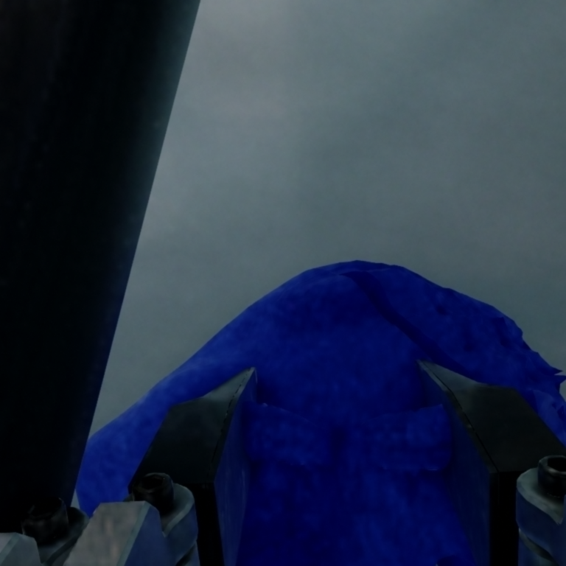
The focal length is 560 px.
**What's the depth of the spot at (x=21, y=451) in this frame?
A. 26 millimeters
B. 43 millimeters
C. 71 millimeters**
C. 71 millimeters

**Depth to the spot at (x=39, y=259), please.
A. 134 millimeters
B. 77 millimeters**
B. 77 millimeters

**Let me know the depth of the spot at (x=559, y=437).
A. 38 millimeters
B. 22 millimeters
C. 65 millimeters
D. 111 millimeters**
D. 111 millimeters

**Depth check: is the spot at (x=396, y=540) in front of the spot at (x=61, y=164) from the camera's point of view?
A. Yes
B. No**
B. No

**Give me the range from the camera to the spot at (x=46, y=114).
A. 85 millimeters
B. 130 millimeters**
A. 85 millimeters

**What is the true 3D distance from the spot at (x=396, y=540) to the spot at (x=21, y=451)?
A. 80 millimeters
B. 52 millimeters**
A. 80 millimeters

**Depth of the spot at (x=102, y=189) from the viewer?
A. 55 millimeters
B. 88 millimeters**
B. 88 millimeters

